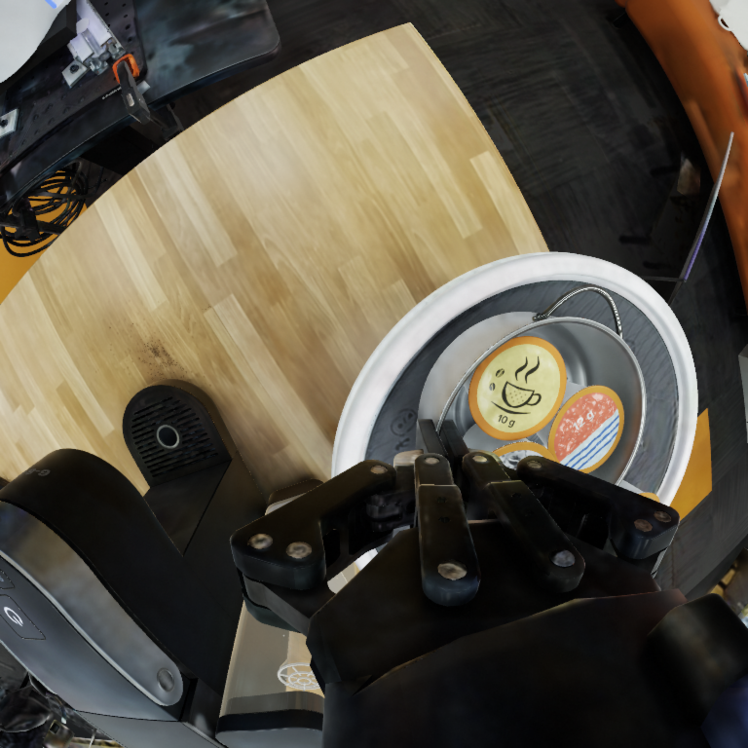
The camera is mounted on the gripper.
wrist-cam gripper alignment to the black coffee maker seen at x=166, y=448 ... left by 25.9 centimetres, then down by 11.0 centimetres
the black coffee maker seen at x=166, y=448 along-axis offset from fingertips ... 19.5 centimetres
